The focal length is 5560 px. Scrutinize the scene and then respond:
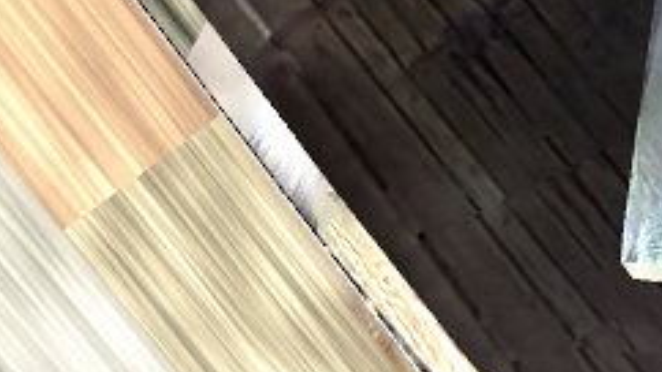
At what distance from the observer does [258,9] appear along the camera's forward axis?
5.18 meters

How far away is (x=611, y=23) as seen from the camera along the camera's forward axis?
4.95 m

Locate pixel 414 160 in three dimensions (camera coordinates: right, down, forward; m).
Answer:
(0.074, -0.023, 4.958)

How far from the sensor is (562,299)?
15.646 ft

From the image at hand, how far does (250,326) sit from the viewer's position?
394.8cm

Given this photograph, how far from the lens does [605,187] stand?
4.83 meters

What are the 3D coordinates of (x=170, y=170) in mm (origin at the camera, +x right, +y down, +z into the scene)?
(-110, -10, 3839)

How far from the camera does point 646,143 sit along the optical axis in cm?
458.6

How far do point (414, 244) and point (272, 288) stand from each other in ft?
3.16

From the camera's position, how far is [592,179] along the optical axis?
4841 mm

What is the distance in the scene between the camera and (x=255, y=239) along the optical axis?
3904 millimetres

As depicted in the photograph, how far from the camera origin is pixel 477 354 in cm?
477.5

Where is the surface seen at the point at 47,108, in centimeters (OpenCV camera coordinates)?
(-19.2, -5.3, 376.5)
